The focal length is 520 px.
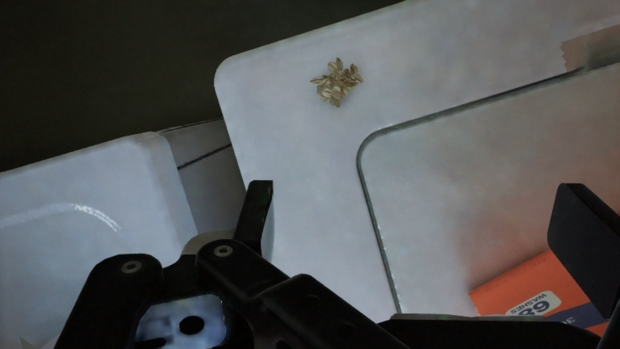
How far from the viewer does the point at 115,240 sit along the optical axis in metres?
0.406

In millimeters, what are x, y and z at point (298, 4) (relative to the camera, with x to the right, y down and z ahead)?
(-28, -412, 1251)

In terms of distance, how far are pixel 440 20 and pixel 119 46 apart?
43.74 inches

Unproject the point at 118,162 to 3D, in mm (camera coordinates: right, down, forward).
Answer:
(-146, -9, 393)

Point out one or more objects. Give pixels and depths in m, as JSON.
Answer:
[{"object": "spilt oats", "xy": [340, 85], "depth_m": 0.377}]

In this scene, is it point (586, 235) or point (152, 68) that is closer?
point (586, 235)

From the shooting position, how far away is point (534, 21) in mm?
364

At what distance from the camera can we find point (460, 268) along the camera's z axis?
1.276ft

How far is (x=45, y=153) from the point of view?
1.353 m

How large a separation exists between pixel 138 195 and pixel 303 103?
145 mm

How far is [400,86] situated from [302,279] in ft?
0.988

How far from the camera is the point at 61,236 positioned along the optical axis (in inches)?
16.10

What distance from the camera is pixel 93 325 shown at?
0.296 feet

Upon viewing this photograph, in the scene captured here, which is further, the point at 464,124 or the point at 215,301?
the point at 464,124

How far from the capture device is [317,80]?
0.379 m

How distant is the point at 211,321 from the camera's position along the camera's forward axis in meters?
0.112

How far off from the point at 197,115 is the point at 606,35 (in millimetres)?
1065
